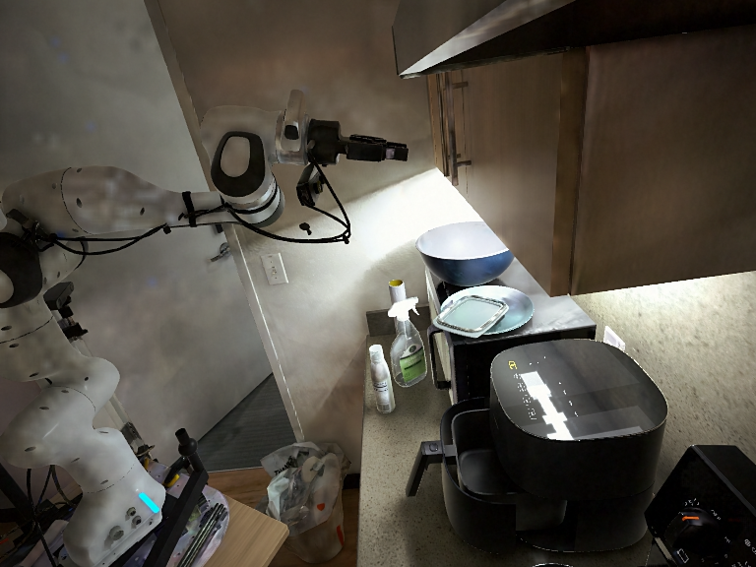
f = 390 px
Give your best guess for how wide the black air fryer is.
roughly 40.9 cm

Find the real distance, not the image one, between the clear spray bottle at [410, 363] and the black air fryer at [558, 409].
roughly 54.7 cm

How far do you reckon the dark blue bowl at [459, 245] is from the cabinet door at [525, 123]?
roughly 82.2 cm

